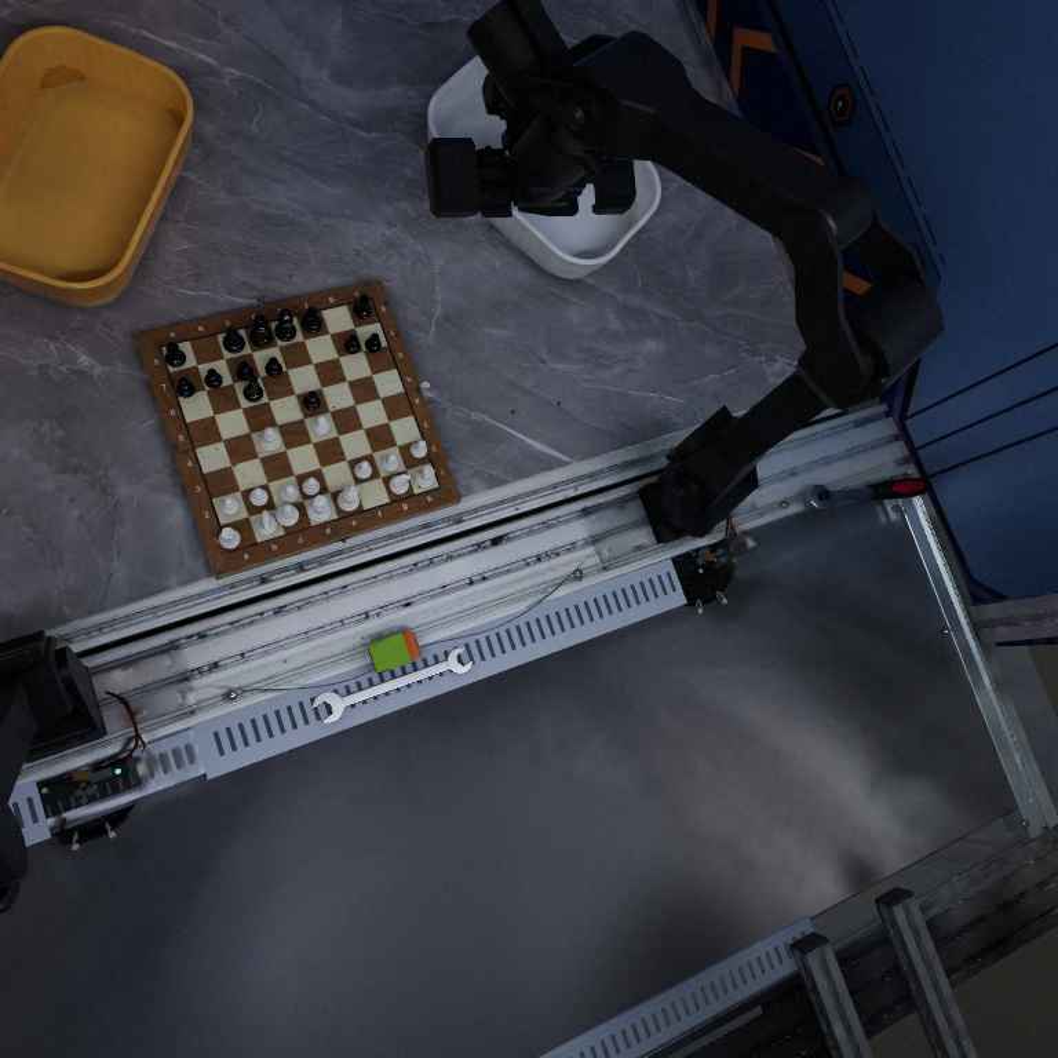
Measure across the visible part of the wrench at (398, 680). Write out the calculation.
Real size ≈ 12.4 cm
Edge pixels: (330, 706), (457, 659)
Size in pixels = sqrt((457 - 330)^2 + (706 - 659)^2) = 135 px
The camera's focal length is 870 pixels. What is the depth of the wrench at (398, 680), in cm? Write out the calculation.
Distance from the camera = focal length * real size / size in pixels = 870 * 12.4 / 135 = 79.9 cm
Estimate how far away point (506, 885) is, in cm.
82.0
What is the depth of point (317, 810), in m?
0.790
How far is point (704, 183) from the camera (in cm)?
58.0
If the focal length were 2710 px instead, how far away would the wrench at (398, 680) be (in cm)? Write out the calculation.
Distance from the camera = focal length * real size / size in pixels = 2710 * 12.4 / 135 = 248.9 cm
